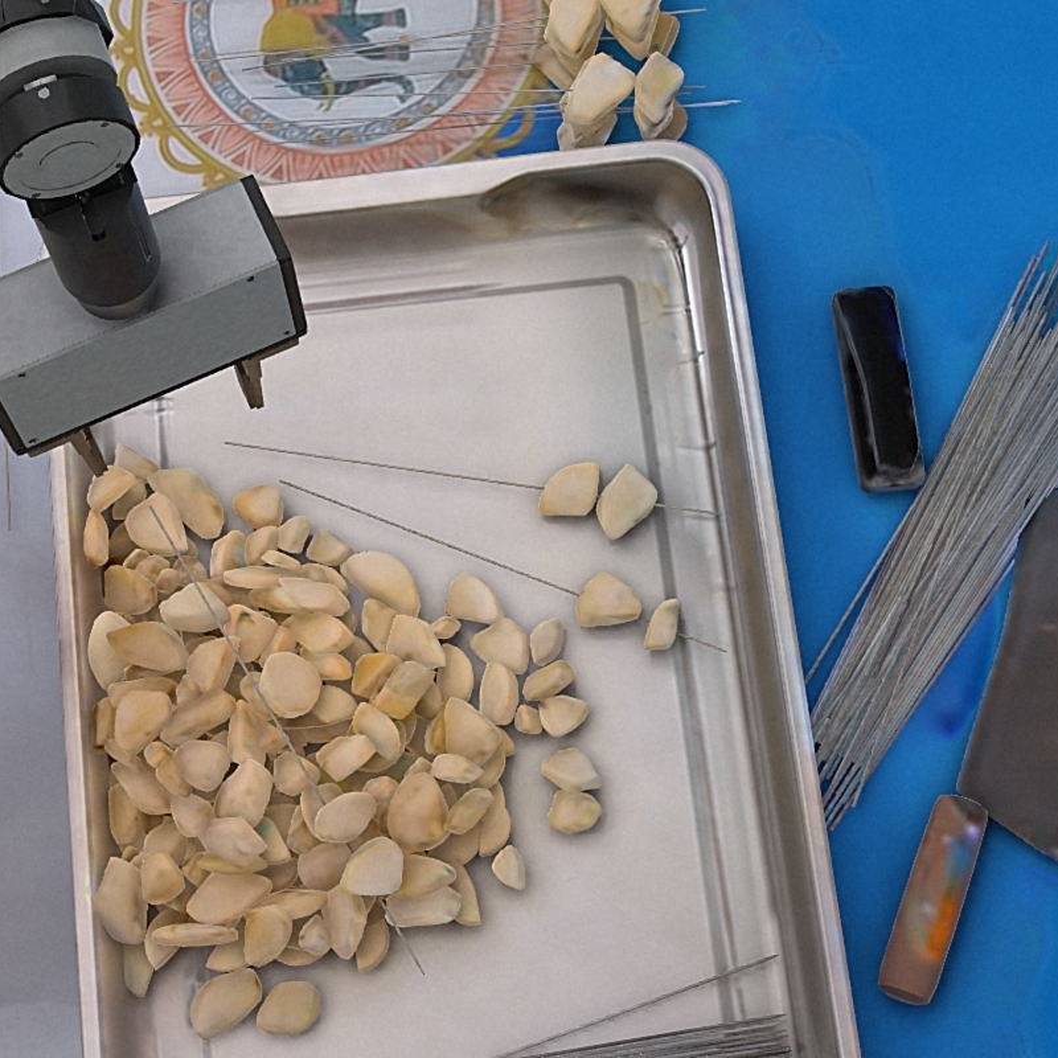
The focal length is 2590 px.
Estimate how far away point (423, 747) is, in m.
1.415
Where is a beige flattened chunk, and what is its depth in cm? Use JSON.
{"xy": [230, 843], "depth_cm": 136.0}
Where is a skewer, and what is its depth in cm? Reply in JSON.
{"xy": [343, 816], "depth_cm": 135.7}
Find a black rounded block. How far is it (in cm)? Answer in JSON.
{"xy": [882, 378], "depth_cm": 146.4}
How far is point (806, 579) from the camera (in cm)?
145.7
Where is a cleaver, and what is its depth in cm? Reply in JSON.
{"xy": [1046, 691], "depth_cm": 142.7}
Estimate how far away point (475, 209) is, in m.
1.494
